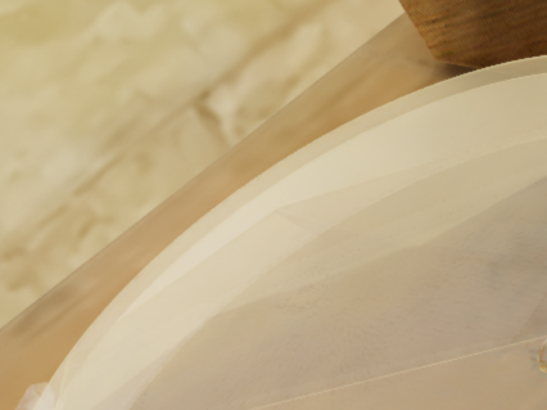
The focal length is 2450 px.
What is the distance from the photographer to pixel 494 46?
38.2cm

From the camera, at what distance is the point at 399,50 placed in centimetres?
41.7

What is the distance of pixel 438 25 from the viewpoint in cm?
39.2

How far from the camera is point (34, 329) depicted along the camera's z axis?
40.9cm
